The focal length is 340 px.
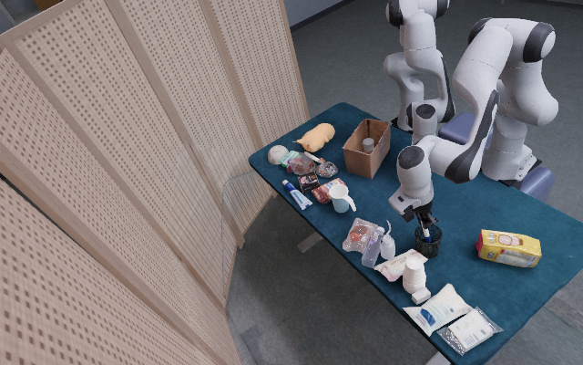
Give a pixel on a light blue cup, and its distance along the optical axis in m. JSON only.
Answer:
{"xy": [338, 190], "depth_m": 1.474}

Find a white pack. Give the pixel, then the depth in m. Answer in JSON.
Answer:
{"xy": [481, 325], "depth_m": 1.028}

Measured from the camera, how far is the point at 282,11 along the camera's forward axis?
2.073m

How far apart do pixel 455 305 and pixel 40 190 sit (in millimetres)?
1165

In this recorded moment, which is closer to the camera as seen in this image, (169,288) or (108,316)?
(108,316)

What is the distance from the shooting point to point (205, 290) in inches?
73.93

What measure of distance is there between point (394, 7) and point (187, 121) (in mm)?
1093

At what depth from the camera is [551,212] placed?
1.267m

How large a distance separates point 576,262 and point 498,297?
287 mm

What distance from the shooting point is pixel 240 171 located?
225.9 cm

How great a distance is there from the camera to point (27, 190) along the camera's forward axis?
673mm

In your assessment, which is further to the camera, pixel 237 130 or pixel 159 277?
pixel 237 130

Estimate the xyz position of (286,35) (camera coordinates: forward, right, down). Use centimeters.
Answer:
(216.7, -3.2, -92.8)

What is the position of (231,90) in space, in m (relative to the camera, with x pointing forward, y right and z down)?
(2.041, -0.355, -0.544)

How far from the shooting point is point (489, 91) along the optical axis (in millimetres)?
891

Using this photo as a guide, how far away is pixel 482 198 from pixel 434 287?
456mm

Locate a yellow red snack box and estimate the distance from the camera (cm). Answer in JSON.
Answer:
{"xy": [530, 246], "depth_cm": 109.3}

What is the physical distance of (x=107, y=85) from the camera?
1289 millimetres

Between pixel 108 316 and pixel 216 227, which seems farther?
pixel 216 227

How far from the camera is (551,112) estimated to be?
1127 millimetres

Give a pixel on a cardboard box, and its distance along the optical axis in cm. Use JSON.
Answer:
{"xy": [382, 131], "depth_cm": 165.8}
